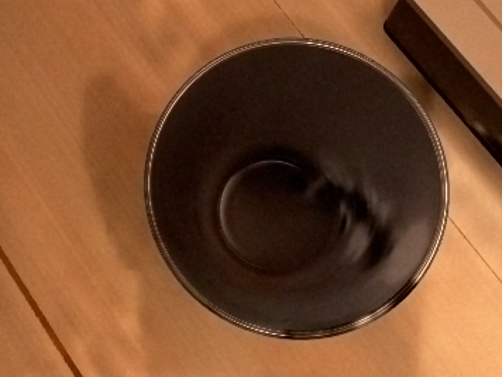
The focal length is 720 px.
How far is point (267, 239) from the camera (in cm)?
27.3
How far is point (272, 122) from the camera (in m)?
0.243
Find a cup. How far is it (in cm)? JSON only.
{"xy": [246, 160], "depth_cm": 27.8}
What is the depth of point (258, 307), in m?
0.194
